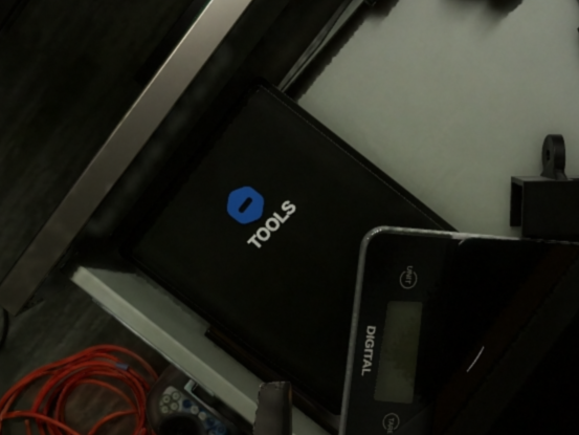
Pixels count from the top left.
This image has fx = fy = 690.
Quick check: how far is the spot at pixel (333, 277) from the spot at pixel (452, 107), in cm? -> 12.7
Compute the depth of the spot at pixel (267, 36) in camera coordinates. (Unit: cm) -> 42.4
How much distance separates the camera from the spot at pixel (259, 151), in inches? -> 15.8
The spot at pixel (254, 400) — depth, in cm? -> 40.1
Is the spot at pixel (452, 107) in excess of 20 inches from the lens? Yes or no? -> no
